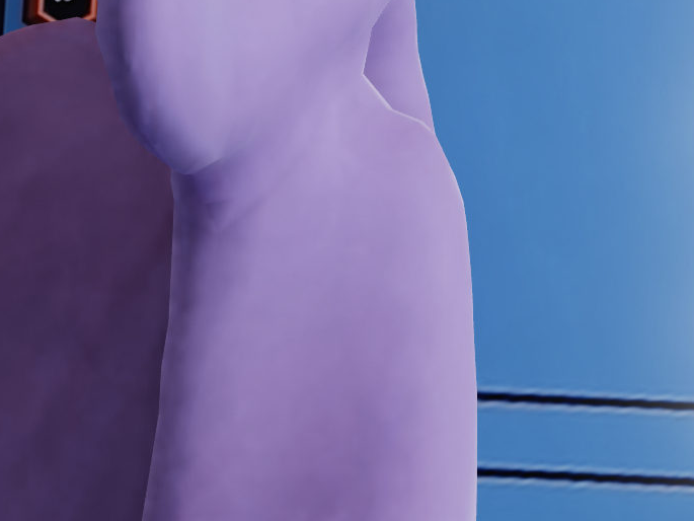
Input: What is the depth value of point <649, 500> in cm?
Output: 50.3cm
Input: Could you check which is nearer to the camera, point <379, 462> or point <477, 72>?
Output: Point <379, 462>
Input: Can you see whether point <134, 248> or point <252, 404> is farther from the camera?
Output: Point <134, 248>
